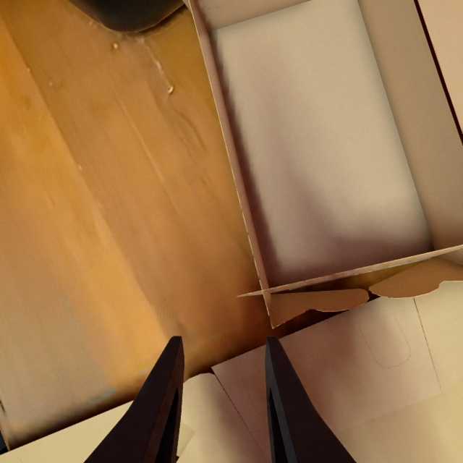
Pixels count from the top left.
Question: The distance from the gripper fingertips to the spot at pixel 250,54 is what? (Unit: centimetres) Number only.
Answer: 17.5

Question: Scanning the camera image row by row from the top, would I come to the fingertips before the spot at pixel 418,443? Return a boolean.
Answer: true

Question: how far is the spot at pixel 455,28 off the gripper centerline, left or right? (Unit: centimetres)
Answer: 10.0 to the right

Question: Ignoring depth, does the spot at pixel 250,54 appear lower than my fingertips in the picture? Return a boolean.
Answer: false

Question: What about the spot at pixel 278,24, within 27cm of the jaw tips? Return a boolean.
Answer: true

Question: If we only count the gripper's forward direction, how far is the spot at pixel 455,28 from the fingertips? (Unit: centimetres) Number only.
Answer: 10.6

